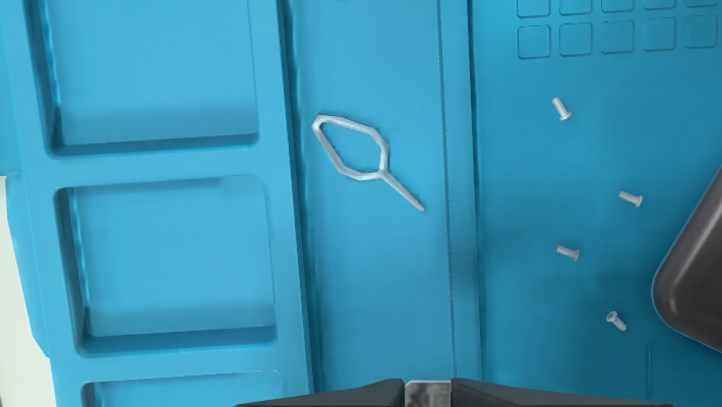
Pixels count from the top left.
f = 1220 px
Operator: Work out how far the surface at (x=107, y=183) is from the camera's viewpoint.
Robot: The surface at (x=107, y=183) sits about 23.1 centimetres away.
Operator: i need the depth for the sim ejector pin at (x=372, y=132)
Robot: I'd estimate 23.6 centimetres.
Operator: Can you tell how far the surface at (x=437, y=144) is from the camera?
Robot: The depth is 23.9 centimetres.
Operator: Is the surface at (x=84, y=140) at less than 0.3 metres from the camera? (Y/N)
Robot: Y
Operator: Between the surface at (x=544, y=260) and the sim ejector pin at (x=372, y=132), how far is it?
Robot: That's roughly 4.4 centimetres.
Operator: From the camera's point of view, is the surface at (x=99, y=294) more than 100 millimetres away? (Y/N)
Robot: Y
